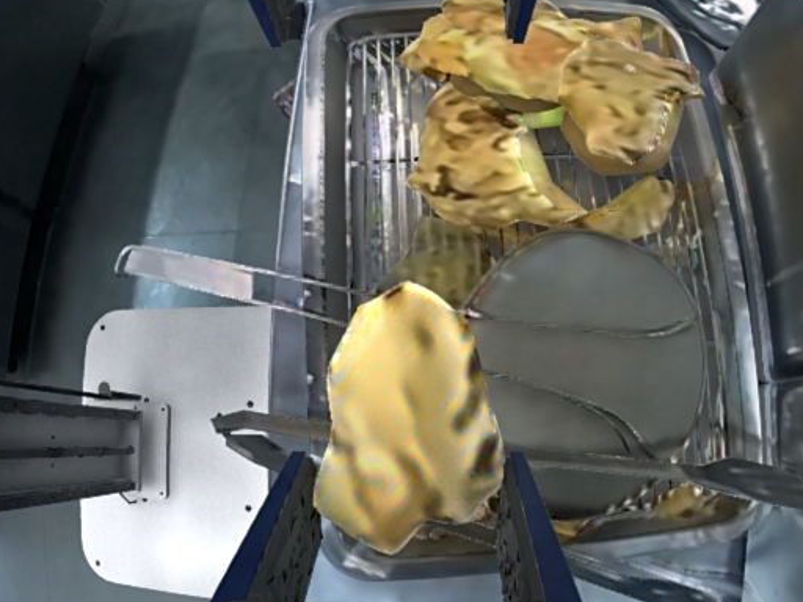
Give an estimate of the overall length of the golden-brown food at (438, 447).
about 6 cm

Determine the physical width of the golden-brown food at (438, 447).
about 4 cm

